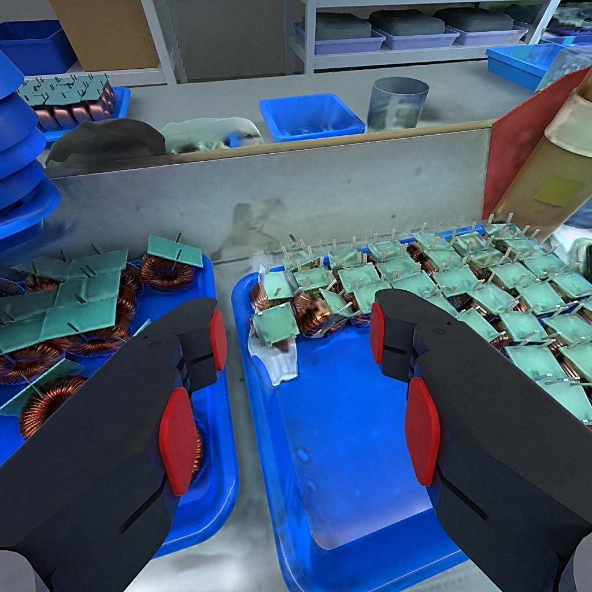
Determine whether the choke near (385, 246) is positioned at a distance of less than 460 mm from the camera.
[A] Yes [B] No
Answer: A
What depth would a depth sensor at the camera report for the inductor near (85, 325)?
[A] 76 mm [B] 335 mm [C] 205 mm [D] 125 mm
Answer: C
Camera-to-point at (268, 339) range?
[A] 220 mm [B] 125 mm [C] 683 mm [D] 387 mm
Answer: A
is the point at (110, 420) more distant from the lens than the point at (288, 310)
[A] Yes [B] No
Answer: B
